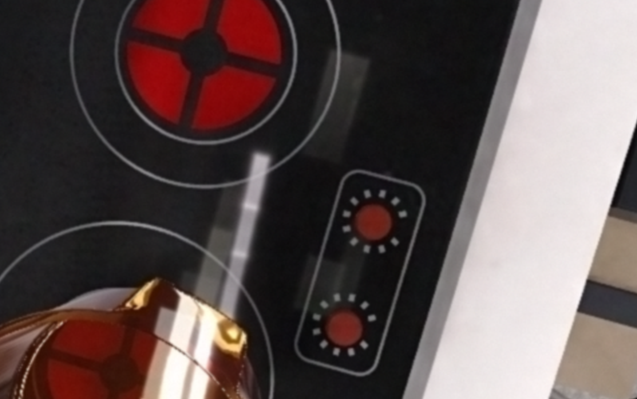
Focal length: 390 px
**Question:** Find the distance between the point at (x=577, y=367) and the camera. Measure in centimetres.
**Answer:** 80.4

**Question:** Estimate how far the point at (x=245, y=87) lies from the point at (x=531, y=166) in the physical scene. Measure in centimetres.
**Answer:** 10.1

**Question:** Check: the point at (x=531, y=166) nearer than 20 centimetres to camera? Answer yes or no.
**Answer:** yes

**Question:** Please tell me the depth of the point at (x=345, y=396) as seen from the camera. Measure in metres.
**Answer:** 0.135

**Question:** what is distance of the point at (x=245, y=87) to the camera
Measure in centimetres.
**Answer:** 12.9

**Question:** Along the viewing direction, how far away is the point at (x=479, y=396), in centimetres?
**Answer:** 14.6

